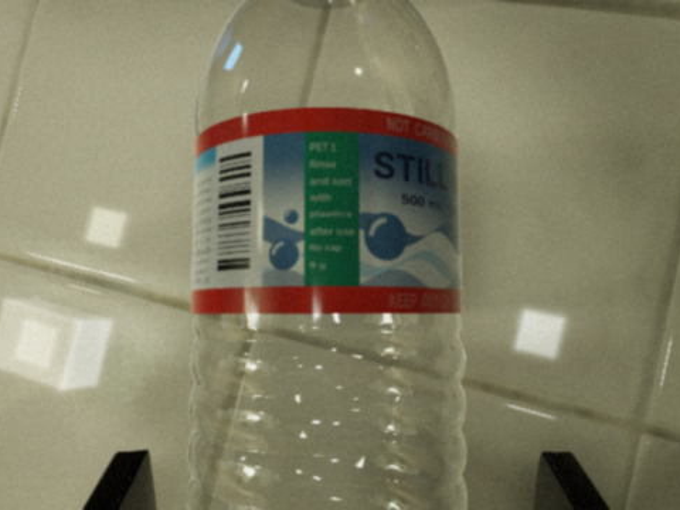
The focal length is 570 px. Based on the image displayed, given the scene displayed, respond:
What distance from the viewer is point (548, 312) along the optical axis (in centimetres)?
15.6

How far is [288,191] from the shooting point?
4.28 inches

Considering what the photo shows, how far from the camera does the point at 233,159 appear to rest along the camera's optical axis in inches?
4.51

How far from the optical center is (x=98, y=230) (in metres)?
0.193

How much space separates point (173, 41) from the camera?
19.4 centimetres

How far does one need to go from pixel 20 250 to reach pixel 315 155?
0.142 m

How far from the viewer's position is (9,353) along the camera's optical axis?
197 millimetres

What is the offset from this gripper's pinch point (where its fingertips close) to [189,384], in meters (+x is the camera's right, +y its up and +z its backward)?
(-0.048, 0.006, -0.039)

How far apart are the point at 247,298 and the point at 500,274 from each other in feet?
0.263

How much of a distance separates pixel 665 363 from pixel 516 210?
54mm

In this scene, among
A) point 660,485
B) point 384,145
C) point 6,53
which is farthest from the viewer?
point 6,53

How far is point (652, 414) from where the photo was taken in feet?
0.484

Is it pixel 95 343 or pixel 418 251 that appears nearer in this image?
pixel 418 251

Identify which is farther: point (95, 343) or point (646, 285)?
point (95, 343)

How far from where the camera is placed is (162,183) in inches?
7.45

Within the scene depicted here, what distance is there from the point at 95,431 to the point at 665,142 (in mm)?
190

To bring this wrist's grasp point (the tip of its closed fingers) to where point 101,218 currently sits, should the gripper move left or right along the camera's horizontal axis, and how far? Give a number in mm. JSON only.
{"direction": "left", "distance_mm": 82}

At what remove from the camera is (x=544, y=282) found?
15.7 centimetres

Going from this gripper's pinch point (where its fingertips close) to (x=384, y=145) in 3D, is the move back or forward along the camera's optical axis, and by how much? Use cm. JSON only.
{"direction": "back", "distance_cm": 2.9}

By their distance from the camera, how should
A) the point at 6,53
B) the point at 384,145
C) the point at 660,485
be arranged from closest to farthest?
the point at 384,145, the point at 660,485, the point at 6,53

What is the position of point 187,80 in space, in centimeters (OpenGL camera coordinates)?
(-5.1, 5.8, -19.1)

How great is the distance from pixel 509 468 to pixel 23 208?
0.180 m

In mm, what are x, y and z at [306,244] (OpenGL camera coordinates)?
(-6, 2, -107)

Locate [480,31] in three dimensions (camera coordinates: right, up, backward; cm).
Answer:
(4.1, 6.5, -16.8)

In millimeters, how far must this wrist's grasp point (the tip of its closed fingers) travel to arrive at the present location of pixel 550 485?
48

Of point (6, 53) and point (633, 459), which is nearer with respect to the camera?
point (633, 459)

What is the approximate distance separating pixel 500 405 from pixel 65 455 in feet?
0.456
